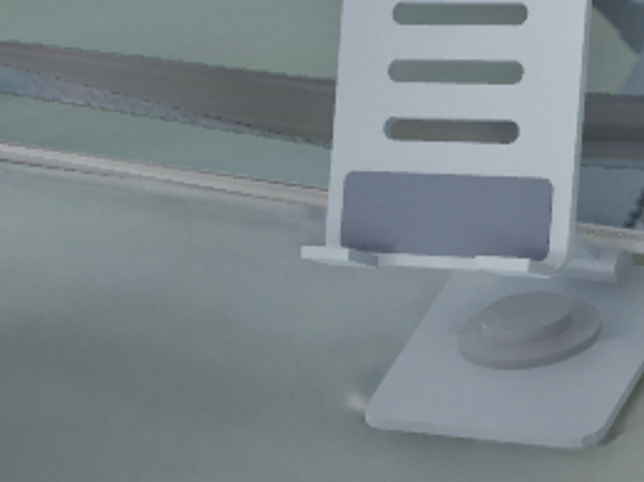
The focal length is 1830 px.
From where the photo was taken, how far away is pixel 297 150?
1.898 ft

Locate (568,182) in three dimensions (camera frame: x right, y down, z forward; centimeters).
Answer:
(5.8, -1.4, 43.2)

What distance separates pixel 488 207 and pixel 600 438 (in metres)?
0.062

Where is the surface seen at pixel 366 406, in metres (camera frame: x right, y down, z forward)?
(0.011, 0.041, 0.461)

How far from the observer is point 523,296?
0.486 meters

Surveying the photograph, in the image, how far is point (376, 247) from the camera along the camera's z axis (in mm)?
460

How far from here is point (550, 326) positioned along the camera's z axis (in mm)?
468

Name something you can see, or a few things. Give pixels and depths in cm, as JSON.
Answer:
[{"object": "light blue-grey phone stand", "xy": [533, 368], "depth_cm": 46.3}]

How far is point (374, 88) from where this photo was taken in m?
0.468

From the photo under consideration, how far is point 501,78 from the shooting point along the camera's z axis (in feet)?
1.667

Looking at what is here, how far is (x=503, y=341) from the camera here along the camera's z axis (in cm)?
47.1

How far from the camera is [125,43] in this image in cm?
61.4
